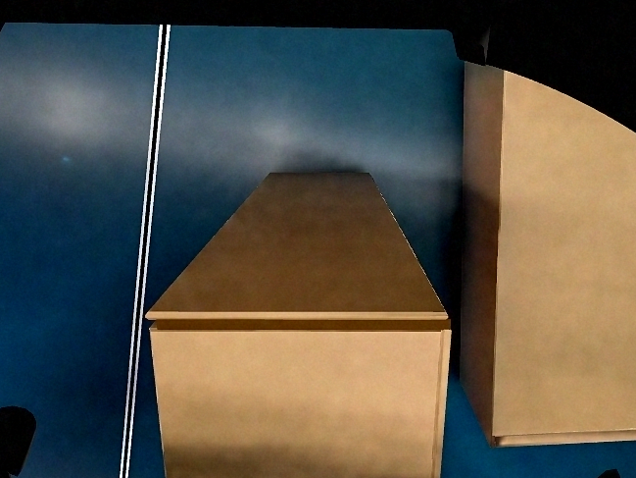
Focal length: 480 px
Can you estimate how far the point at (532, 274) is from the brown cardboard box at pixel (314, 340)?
approx. 0.158 m
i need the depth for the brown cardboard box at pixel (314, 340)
approx. 0.089 m
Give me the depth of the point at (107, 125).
approx. 0.262 m
